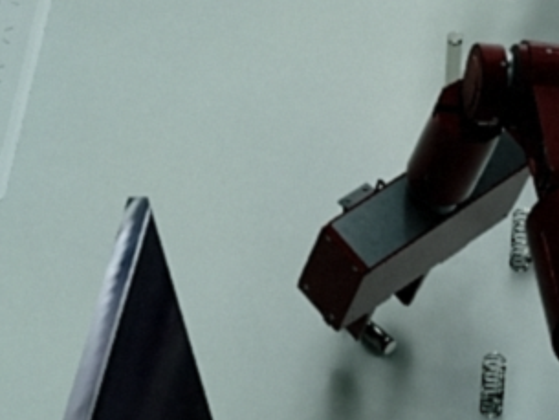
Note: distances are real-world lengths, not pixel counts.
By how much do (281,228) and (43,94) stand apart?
0.227m

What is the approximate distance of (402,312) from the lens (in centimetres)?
256.8

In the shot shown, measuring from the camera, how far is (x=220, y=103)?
271.5 centimetres

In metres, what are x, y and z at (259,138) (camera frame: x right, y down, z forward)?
(-0.015, -0.053, 2.689)

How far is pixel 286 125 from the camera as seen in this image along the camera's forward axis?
8.855 ft

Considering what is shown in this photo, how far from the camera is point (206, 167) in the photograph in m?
2.668

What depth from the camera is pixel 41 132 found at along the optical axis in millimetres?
2693

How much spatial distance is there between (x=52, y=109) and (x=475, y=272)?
0.354m

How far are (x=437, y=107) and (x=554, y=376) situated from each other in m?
0.307

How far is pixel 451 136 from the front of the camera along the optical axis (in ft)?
7.507

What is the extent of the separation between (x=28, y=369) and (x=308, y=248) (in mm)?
229

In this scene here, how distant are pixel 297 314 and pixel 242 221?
10.0 cm

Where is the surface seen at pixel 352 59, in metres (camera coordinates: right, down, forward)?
(0.056, -0.115, 2.748)

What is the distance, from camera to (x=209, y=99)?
8.917 feet

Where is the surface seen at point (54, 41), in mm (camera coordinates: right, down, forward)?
(-173, -129, 2762)

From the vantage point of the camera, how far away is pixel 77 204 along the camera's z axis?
264.2 centimetres

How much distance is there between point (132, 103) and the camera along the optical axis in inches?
106.89
